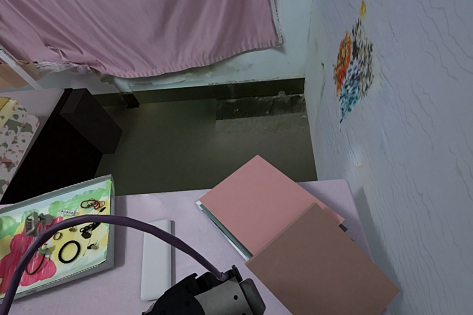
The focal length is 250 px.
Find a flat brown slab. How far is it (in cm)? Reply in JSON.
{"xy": [324, 255], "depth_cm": 50.6}
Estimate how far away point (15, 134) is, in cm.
122.5
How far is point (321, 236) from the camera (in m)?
0.51
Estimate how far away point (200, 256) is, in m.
0.23
